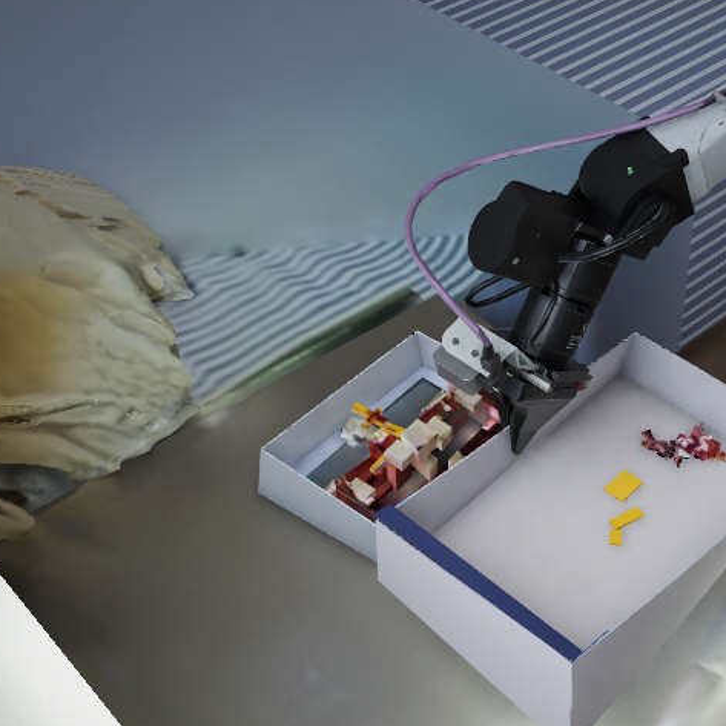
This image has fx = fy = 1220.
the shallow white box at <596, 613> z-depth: 0.98m
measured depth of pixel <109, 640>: 1.10m
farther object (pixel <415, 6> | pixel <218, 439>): pixel <415, 6>
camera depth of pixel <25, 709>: 0.70m
